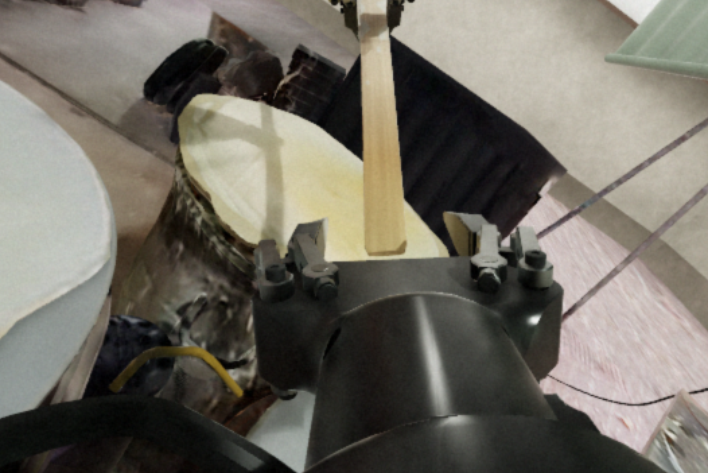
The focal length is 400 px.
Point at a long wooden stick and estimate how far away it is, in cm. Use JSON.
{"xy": [373, 33], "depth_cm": 36.3}
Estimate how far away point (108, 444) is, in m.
0.394
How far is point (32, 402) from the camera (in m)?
0.174
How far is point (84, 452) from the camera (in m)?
0.386
